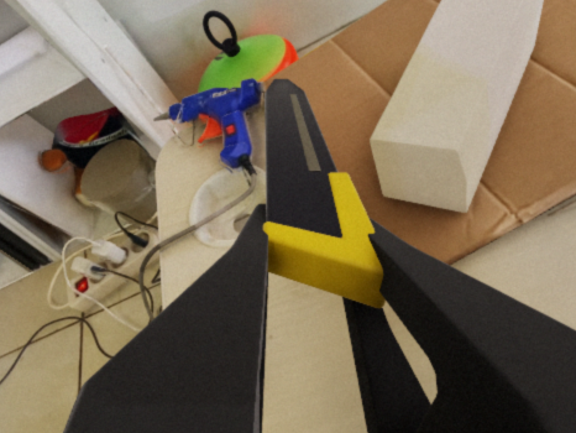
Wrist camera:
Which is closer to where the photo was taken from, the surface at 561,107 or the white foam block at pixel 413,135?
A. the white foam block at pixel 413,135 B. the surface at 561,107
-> A. the white foam block at pixel 413,135
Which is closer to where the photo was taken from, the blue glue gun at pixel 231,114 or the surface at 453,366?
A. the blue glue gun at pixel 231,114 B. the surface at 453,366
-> B. the surface at 453,366
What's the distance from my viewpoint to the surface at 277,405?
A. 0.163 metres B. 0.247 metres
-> B. 0.247 metres
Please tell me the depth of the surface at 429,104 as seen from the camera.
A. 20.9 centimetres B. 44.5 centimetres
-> A. 20.9 centimetres
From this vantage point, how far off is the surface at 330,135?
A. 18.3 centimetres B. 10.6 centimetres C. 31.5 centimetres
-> C. 31.5 centimetres
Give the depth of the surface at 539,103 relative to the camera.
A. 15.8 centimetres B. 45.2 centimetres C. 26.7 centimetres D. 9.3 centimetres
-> C. 26.7 centimetres
